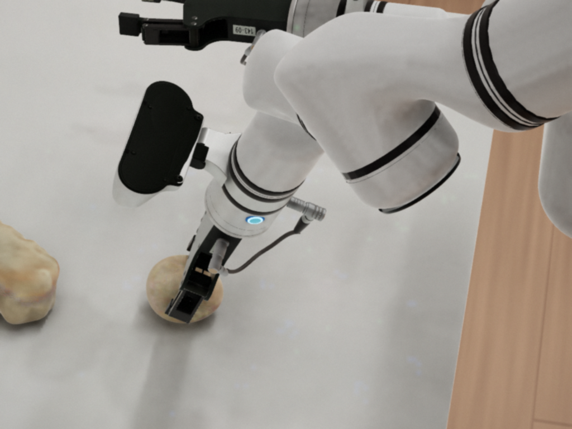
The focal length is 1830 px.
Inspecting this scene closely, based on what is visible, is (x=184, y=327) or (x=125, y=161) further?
(x=184, y=327)

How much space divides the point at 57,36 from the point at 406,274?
0.495 meters

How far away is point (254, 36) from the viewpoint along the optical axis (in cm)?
162.5

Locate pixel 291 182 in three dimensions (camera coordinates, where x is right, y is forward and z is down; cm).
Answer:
(0.4, 132.5, -2.3)

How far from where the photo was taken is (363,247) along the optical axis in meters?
1.641

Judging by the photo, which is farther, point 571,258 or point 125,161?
point 571,258

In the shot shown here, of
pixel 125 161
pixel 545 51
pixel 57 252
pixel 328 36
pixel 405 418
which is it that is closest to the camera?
pixel 545 51

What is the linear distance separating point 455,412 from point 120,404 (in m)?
1.109

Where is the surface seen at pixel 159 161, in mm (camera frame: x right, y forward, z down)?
(-92, 1333, -39)

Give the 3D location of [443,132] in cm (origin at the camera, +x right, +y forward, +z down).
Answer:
(8.9, 103.5, -4.6)

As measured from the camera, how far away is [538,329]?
2655 millimetres

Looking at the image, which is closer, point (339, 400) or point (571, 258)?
point (339, 400)

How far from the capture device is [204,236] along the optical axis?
1.441 meters

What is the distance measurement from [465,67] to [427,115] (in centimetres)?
7.0

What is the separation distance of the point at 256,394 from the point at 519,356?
117.2cm

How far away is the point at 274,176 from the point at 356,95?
313 millimetres

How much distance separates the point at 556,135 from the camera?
1.148 m

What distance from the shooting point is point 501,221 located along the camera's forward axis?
9.325 ft

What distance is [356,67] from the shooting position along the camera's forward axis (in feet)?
3.278

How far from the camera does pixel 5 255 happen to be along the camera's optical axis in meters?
1.555

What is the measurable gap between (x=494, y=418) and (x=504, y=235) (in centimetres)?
39.5

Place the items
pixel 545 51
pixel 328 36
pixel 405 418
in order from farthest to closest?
pixel 405 418, pixel 328 36, pixel 545 51

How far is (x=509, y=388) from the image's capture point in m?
2.559
